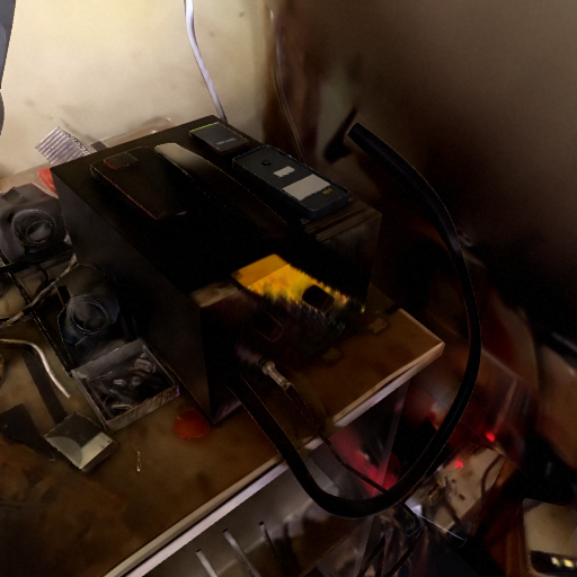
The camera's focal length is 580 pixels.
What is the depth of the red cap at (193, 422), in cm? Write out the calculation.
Actual span ~ 2.6 cm
Edges: (183, 437), (200, 413)
Apparent span = sqrt((200 - 183)**2 + (437 - 413)**2) = 29 px
Distance = focal length * actual span / apparent span = 580 * 2.6 / 29 = 52.0 cm
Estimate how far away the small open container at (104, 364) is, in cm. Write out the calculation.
Actual span ~ 7.3 cm
Edges: (89, 403), (161, 361)
Apparent span = sqrt((161 - 89)**2 + (403 - 361)**2) = 83 px
Distance = focal length * actual span / apparent span = 580 * 7.3 / 83 = 51.0 cm
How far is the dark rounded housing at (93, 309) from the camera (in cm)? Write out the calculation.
Actual span ~ 5.8 cm
Edges: (58, 322), (120, 301)
Apparent span = sqrt((120 - 58)**2 + (322 - 301)**2) = 65 px
Distance = focal length * actual span / apparent span = 580 * 5.8 / 65 = 51.8 cm
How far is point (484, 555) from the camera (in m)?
0.819
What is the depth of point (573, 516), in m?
0.827
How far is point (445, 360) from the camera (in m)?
0.942
